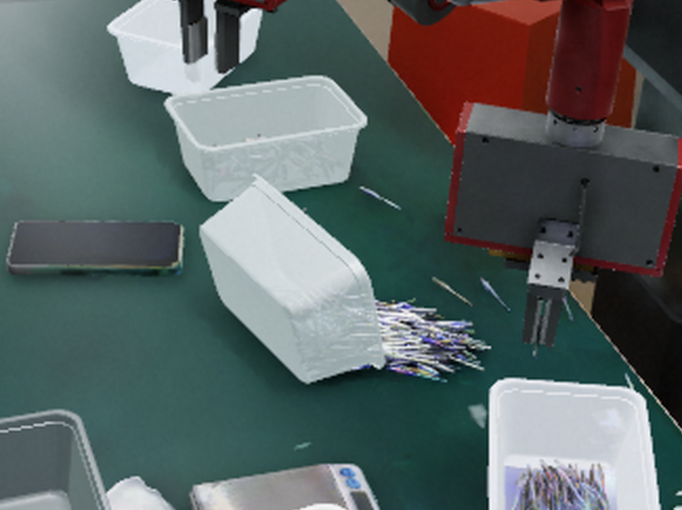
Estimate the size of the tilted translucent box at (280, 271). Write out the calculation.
Real size ≈ 18.1 cm
Edge pixels: (220, 211), (378, 369)
Size in the image = sqrt((378 - 220)^2 + (369 - 211)^2) = 223 px
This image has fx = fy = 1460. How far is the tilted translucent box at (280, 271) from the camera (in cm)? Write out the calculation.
Depth = focal length * real size / size in the image = 1460 * 18.1 / 223 = 118.5 cm
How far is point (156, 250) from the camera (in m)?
1.287
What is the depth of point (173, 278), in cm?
127.4
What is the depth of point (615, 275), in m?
1.360
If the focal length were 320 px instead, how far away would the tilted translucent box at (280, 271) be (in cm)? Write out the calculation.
Depth = focal length * real size / size in the image = 320 * 18.1 / 223 = 26.0 cm
